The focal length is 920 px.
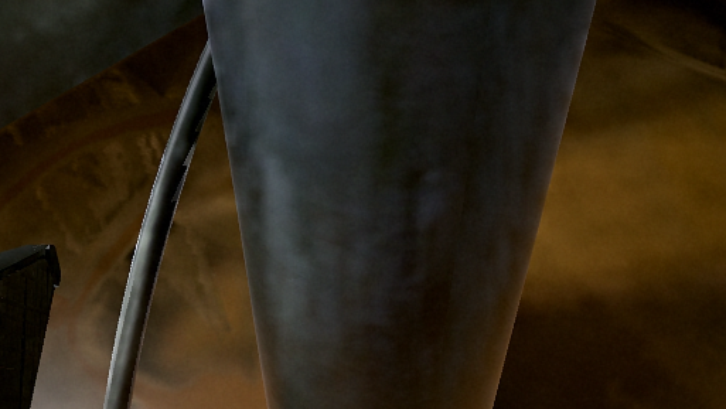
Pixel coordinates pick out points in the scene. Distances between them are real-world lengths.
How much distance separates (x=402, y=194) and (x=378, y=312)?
33 millimetres

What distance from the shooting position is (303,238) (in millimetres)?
155

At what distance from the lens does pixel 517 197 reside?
152 millimetres

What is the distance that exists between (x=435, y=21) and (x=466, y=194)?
36mm

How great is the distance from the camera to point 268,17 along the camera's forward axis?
120 mm

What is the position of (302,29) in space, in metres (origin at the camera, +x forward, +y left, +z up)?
(0.118, 0.008, 0.023)

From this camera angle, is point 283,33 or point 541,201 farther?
point 541,201

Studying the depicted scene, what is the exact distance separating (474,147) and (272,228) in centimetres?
4.3

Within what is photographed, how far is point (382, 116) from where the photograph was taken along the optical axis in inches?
4.98

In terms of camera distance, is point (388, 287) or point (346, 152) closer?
point (346, 152)

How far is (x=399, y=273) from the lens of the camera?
0.512ft

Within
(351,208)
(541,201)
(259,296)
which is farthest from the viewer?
(259,296)

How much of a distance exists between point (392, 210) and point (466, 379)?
0.066 meters

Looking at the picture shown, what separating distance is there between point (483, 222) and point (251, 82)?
45 millimetres

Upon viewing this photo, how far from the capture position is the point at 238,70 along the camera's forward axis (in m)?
0.134

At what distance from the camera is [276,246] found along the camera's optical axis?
6.44 inches

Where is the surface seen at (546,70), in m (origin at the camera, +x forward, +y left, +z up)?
(0.130, -0.026, 0.019)

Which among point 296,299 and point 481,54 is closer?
point 481,54

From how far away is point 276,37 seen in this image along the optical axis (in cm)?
12.2

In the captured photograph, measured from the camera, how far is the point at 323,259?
0.157 m

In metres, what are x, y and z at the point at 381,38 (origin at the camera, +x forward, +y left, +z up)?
(0.116, -0.002, 0.021)

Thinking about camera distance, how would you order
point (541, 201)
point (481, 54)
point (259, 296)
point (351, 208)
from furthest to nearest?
point (259, 296) → point (541, 201) → point (351, 208) → point (481, 54)

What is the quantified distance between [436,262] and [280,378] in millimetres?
66
